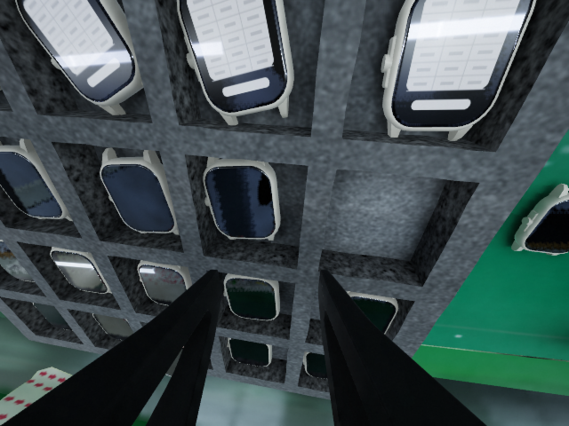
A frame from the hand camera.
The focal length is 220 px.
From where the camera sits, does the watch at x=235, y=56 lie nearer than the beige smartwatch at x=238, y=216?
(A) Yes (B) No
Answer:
A
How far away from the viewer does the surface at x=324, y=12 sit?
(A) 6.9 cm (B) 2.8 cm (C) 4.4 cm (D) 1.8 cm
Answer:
A
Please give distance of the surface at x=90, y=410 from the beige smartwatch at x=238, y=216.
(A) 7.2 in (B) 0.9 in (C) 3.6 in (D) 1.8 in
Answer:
C
